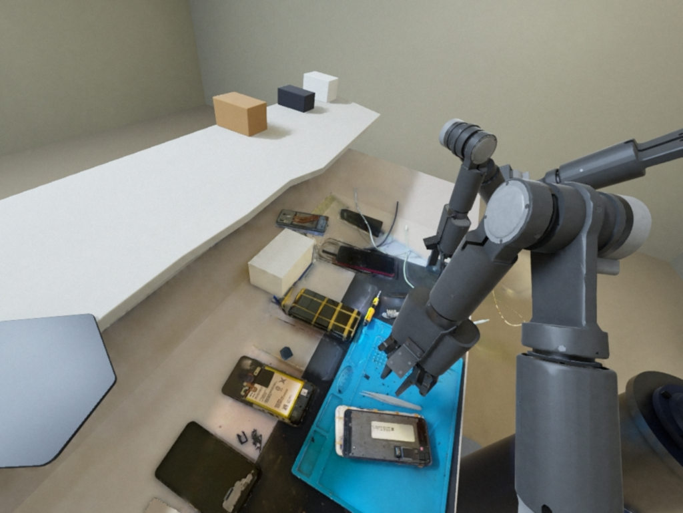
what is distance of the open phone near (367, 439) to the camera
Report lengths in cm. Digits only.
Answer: 44.9
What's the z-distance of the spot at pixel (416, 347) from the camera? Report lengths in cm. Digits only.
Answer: 34.2
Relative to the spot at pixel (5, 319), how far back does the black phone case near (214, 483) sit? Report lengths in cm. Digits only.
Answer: 9.2
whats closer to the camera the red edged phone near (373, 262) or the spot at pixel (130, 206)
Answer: spot at pixel (130, 206)
